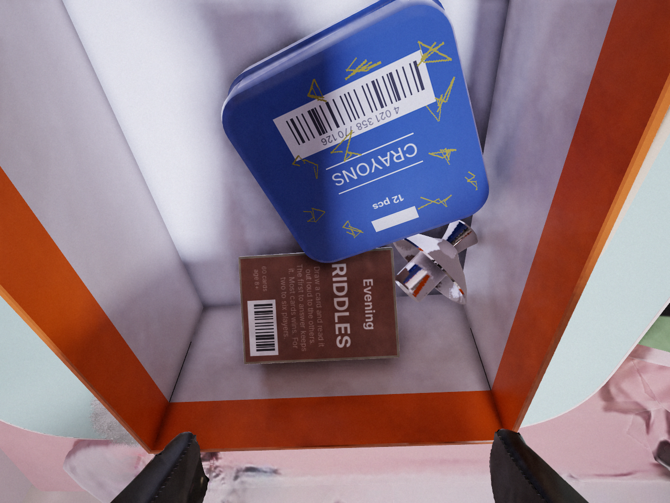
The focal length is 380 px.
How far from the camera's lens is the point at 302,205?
11.5 cm

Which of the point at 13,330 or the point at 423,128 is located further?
the point at 13,330

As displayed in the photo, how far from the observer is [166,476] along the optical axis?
75 mm

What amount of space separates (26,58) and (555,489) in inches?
5.75

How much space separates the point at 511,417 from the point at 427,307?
59mm

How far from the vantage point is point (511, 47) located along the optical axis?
0.341 ft

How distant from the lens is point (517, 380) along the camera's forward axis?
0.373 feet

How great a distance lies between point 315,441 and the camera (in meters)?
0.130

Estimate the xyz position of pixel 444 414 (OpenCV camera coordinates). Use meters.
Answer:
(0.038, 0.057, 0.134)

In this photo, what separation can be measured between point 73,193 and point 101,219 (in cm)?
1.3

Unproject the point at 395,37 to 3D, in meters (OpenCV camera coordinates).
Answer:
(0.014, -0.048, 0.086)

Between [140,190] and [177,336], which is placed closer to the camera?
[140,190]

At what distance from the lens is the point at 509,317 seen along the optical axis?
0.117 meters

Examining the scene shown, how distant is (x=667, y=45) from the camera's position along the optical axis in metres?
0.053

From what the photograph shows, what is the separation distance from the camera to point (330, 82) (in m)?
0.092

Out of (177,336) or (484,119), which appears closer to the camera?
(484,119)

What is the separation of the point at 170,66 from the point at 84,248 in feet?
0.193
